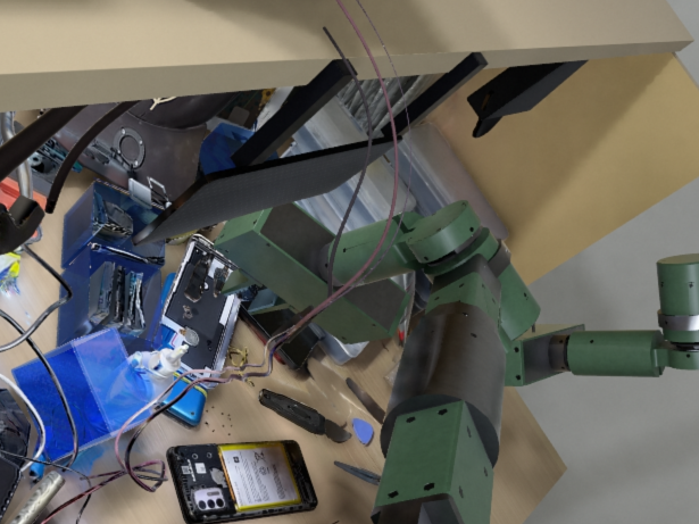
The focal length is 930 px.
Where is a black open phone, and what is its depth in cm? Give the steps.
Position in the image: (259, 479)
Endpoints: (237, 443), (247, 519)
Span in pixels = sqrt((247 - 237)^2 + (519 - 443)^2) = 77 px
Physical span ≈ 7.4 cm
Distance from the camera = focal length * physical span / span in pixels = 930 * 7.4 / 77 = 89.4 cm
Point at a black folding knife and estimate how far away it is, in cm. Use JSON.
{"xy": [322, 426], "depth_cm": 97.5}
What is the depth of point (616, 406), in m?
2.113
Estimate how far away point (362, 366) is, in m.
1.089
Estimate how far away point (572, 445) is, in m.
2.196
